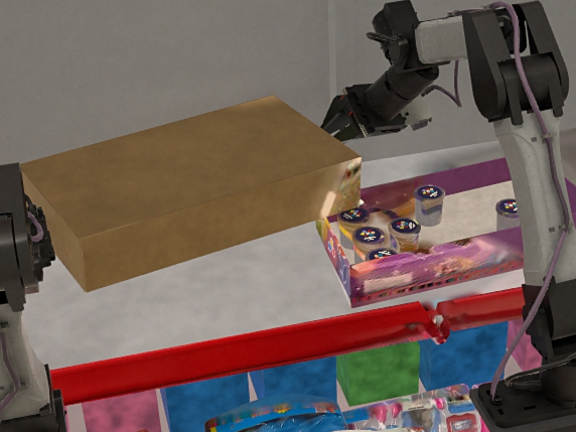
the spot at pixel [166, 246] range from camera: 5 feet
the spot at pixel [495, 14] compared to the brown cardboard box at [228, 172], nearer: The spot at pixel [495, 14]
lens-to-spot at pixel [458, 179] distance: 6 feet
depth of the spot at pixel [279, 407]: 5 feet
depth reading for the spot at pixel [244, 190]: 5 feet
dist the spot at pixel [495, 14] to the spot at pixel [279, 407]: 2 feet
